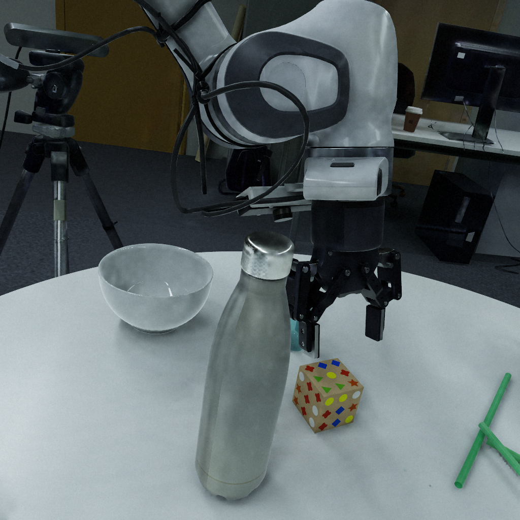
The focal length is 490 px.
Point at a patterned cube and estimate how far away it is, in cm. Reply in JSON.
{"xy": [321, 392], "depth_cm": 52.3}
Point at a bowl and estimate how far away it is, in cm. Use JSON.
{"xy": [184, 278], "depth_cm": 72.6}
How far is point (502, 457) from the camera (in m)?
0.550
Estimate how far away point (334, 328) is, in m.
0.741
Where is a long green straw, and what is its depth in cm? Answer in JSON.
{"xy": [468, 462], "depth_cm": 52.5}
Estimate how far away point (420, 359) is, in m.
0.700
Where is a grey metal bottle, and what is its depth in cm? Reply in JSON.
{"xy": [244, 354], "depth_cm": 37.4}
